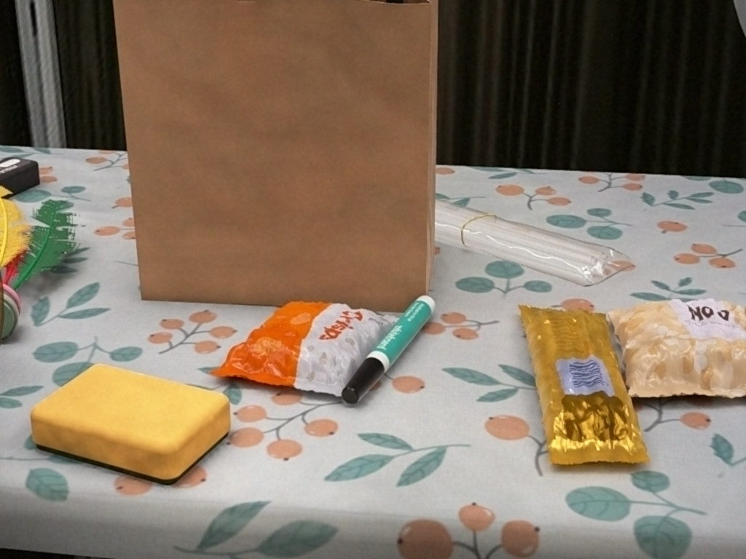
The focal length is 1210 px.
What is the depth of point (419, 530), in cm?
64.1
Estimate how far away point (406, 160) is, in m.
0.841
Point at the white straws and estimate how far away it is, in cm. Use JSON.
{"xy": [490, 232], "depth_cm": 97.3}
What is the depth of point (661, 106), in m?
1.307
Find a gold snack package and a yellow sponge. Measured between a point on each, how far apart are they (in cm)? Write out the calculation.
Gold snack package: pixel (611, 429), depth ~ 70.3 cm
Yellow sponge: pixel (148, 441), depth ~ 66.3 cm
Offset across the image ~ 26.1 cm
Depth offset = 70.3 - 66.3 = 4.0 cm
Distance = sqrt(offset across the image**2 + depth offset**2) = sqrt(26.1**2 + 4.0**2) = 26.4 cm
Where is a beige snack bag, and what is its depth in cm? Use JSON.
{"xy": [696, 354], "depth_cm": 76.7}
